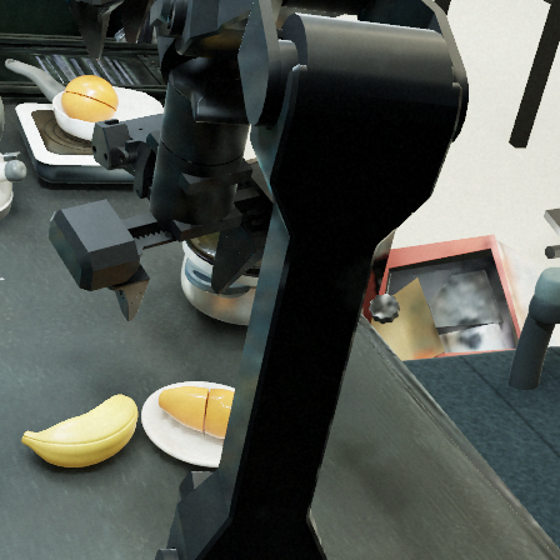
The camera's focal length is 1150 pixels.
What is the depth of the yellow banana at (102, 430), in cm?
83.2
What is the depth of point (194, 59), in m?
0.722
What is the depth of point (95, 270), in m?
0.739
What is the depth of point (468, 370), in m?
1.494
